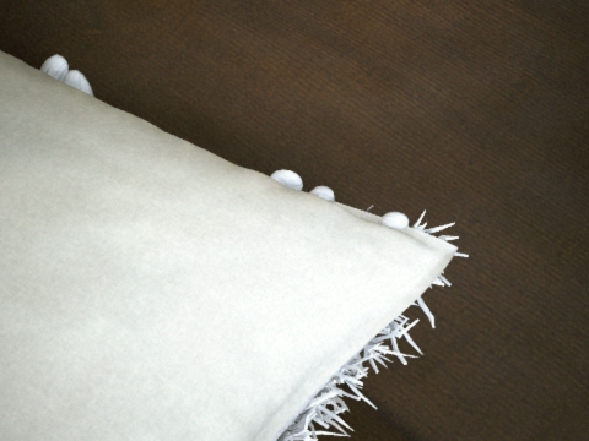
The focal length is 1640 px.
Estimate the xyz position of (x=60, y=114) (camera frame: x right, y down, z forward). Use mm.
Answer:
(-107, -49, 755)

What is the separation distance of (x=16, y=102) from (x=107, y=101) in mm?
210

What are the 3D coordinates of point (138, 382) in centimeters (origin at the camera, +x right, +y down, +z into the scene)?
(-6.3, 6.6, 66.2)

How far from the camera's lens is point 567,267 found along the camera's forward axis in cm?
91.8

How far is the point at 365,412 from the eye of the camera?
2.813 feet

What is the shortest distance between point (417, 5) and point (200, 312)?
405mm

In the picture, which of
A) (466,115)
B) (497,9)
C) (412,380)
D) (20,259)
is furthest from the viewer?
(497,9)

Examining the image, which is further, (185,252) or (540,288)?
(540,288)

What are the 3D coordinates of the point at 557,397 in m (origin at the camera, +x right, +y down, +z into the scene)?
(0.140, 0.094, 0.871)

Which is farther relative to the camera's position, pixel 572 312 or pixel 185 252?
pixel 572 312

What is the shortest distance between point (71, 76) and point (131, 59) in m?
0.153

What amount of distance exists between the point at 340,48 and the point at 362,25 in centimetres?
2.9

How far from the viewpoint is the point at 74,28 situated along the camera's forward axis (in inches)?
39.17

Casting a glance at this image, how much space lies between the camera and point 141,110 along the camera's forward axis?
96.0cm

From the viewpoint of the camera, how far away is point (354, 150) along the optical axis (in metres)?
0.955

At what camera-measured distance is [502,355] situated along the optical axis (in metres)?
0.878

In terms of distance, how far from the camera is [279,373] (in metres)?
0.707

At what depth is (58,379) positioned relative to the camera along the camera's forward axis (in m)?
0.647

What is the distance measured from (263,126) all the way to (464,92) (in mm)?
127

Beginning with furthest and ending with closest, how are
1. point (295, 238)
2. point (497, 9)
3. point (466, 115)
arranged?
point (497, 9)
point (466, 115)
point (295, 238)

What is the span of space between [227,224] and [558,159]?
0.306 meters

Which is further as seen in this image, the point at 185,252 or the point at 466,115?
the point at 466,115

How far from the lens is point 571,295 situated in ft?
2.974
